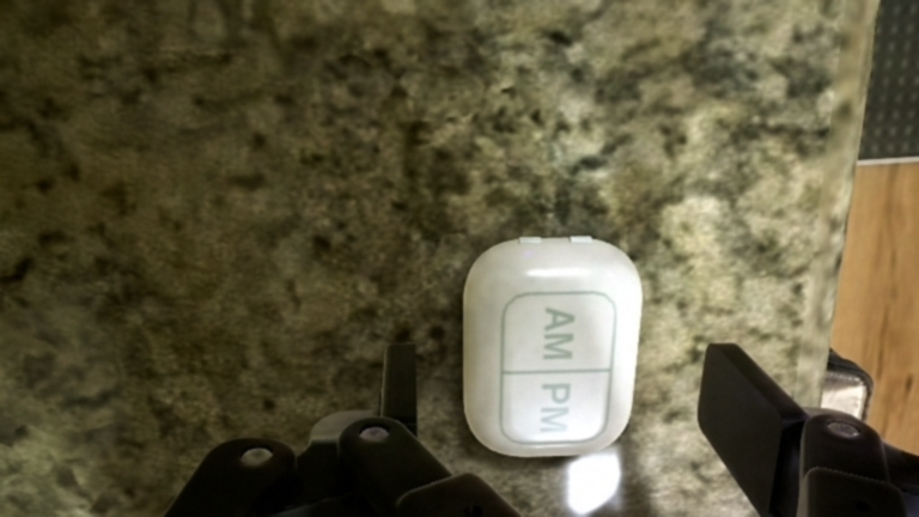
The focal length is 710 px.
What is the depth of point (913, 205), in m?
1.229
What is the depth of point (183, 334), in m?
0.191
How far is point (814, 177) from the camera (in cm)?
18.4
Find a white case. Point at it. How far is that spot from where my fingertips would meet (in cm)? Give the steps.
Where the fingertips would meet: at (552, 368), depth ≈ 17.1 cm
White case: at (535, 379), depth ≈ 17.6 cm
Ahead = object depth − fingertip depth = 17.6 − 17.1 = 0.5 cm
Right of the fingertips ≈ -0.4 cm
Down from the fingertips ≈ 0.4 cm
Straight-line distance = √(ahead² + right² + down²) = √(0.5² + (-0.4)² + 0.4²) = 0.8 cm
